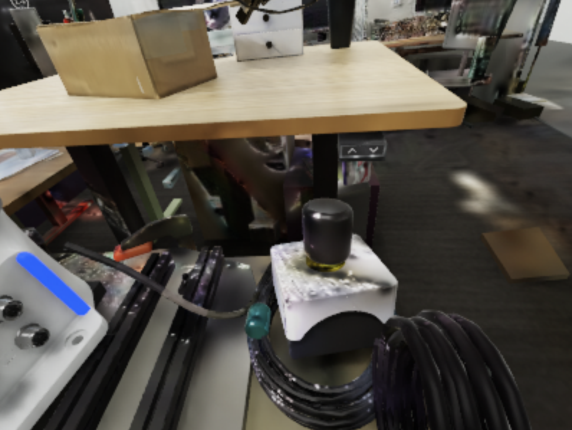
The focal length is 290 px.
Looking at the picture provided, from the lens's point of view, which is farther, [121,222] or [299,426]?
[121,222]

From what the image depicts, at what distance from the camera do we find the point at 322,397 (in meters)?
0.192

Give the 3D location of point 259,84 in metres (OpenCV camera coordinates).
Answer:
(-0.045, -0.218, 0.507)

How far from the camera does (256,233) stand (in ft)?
5.235

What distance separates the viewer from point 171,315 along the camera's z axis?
28.5 centimetres

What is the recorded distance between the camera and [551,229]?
5.066 ft

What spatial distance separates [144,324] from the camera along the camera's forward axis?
0.888 feet

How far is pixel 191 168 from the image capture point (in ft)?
4.758

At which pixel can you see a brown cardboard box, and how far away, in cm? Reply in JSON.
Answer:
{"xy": [82, 63], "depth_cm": 49.6}

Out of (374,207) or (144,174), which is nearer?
(374,207)

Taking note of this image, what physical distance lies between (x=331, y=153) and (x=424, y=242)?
1.100m

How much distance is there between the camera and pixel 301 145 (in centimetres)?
165.9

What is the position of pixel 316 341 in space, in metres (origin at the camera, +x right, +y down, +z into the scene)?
(0.021, 0.088, 0.199)

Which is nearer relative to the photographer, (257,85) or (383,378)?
(383,378)

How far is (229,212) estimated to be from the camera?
1.582 meters

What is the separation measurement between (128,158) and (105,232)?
62.6 cm

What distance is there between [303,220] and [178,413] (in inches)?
6.34

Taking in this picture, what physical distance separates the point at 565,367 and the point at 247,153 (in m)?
1.435
